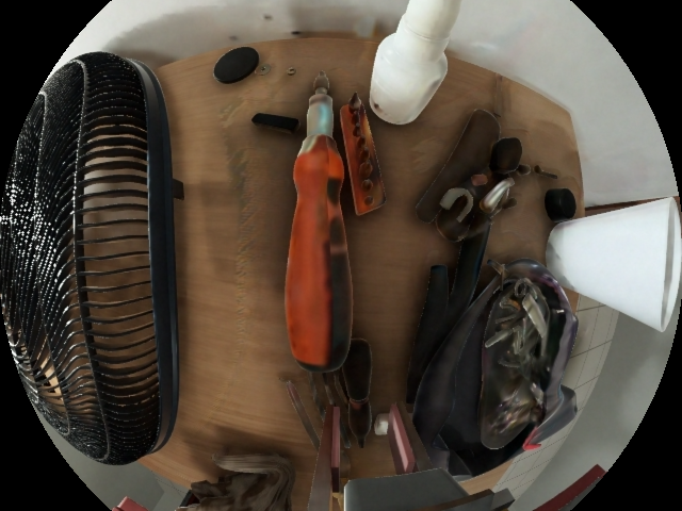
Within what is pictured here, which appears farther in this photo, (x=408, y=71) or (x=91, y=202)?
(x=91, y=202)

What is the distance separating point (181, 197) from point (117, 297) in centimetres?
12.3

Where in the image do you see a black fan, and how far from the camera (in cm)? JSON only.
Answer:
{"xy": [132, 423], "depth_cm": 9.2}

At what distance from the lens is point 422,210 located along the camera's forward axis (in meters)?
0.135

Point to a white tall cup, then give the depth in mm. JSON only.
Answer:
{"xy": [596, 265], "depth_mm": 87}

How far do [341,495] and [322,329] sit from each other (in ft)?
0.566

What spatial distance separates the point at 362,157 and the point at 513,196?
0.394ft

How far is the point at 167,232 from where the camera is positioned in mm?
124

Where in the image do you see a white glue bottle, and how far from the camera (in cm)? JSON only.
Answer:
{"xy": [406, 71], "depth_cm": 8.4}

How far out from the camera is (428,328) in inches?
5.35

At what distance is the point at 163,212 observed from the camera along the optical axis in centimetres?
12.2

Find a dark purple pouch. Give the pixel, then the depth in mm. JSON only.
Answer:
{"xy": [455, 364], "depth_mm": 123}

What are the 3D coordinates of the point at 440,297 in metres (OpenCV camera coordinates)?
(0.061, 0.026, 0.134)

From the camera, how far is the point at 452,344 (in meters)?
0.127

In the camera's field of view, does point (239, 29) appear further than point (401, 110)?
Yes

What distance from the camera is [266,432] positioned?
0.507ft

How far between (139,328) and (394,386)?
176 mm

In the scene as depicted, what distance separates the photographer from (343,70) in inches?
5.35

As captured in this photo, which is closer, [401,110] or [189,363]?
[401,110]

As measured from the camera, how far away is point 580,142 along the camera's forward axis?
0.212 metres

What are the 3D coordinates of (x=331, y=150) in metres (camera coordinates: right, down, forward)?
(-0.005, -0.056, 0.118)
